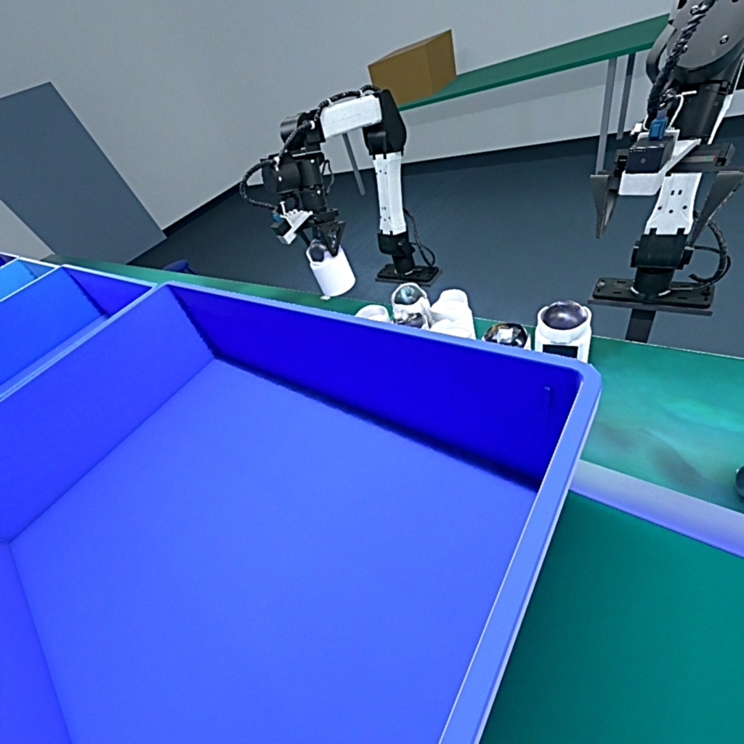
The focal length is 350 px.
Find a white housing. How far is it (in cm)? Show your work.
Location: (342, 280)
Endpoints: (324, 252), (341, 293)
Size in pixels = √((341 − 324)² + (293 − 252)²) = 44 px
Physical size ≈ 11.5 cm
Distance from the camera = focal length × physical size ÷ size in pixels = 350 × 11.5 ÷ 44 = 91.5 cm
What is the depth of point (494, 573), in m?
0.276
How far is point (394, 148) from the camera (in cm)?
85.6
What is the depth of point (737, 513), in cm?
25.9
